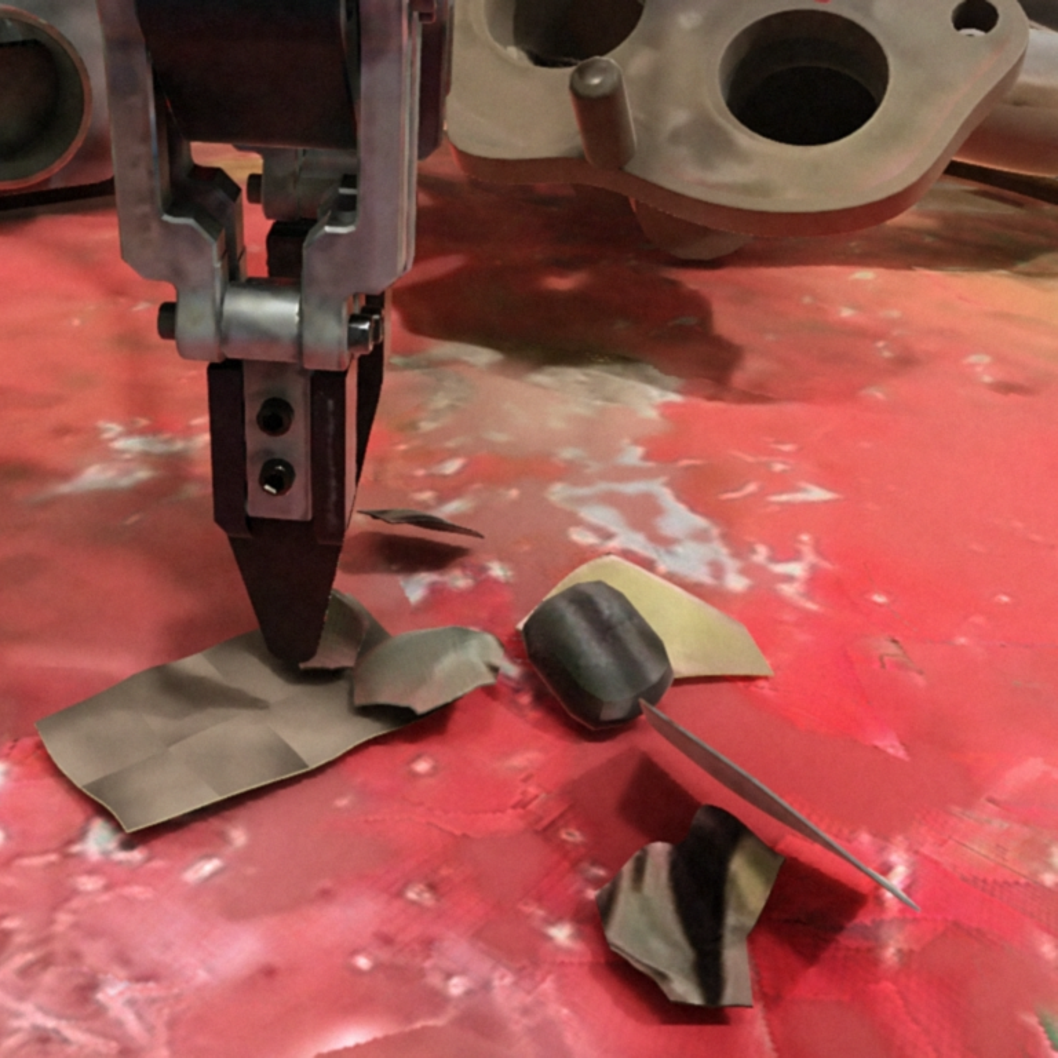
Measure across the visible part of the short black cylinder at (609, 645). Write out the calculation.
Real size: about 2.1 cm
Opposite edges: (551, 690), (644, 619)
Size in the image = sqrt((644 - 551)^2 + (690 - 619)^2) = 117 px
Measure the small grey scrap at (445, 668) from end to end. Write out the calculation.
Real size: about 2.6 cm
Opposite edges: (352, 680), (501, 661)
Size in the image = sqrt((501 - 352)^2 + (680 - 661)^2) = 150 px
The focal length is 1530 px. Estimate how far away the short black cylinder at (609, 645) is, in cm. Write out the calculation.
Distance = focal length * real size / size in the image = 1530 * 2.1 / 117 = 27.5 cm
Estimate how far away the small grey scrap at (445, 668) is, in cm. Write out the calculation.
Distance = focal length * real size / size in the image = 1530 * 2.6 / 150 = 26.5 cm
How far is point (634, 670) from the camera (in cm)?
26.0
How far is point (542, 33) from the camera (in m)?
0.40
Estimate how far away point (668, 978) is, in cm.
21.3
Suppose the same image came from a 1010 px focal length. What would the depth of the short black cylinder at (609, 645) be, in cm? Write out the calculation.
Distance = focal length * real size / size in the image = 1010 * 2.1 / 117 = 18.1 cm
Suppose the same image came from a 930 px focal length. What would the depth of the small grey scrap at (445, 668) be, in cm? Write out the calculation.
Distance = focal length * real size / size in the image = 930 * 2.6 / 150 = 16.1 cm
